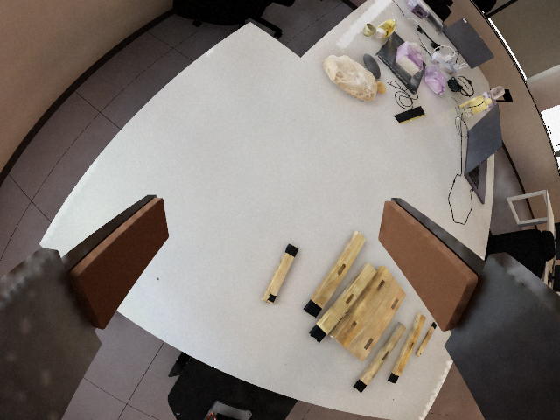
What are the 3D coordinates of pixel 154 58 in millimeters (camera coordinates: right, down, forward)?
(-751, -908, 1201)

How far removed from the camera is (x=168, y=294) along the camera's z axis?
1.457ft

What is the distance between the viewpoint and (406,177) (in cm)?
74.6

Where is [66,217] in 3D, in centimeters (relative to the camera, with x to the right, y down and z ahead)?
(-42.5, 1.5, 38.2)

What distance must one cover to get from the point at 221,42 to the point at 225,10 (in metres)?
1.042

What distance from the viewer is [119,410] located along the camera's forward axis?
850 mm

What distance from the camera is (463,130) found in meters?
1.008

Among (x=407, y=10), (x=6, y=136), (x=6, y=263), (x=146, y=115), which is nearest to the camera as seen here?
(x=146, y=115)

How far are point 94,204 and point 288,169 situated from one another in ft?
1.419

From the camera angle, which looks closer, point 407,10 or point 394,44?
point 394,44

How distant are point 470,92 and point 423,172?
103.6 cm

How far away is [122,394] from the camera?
885 mm

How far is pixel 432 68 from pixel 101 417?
2.455 m

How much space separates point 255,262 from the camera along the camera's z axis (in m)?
0.521

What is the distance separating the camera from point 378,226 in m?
0.666

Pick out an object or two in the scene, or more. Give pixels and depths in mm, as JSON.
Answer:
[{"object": "open laptop", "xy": [489, 137], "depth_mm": 813}, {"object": "dark grey rectangular slab", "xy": [392, 45], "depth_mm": 847}, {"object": "wooden slotted seat board", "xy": [368, 330], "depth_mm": 578}, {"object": "wooden stool leg", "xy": [405, 354], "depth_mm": 629}]

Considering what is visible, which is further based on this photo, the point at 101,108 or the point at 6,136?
the point at 101,108

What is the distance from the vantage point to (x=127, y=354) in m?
0.947
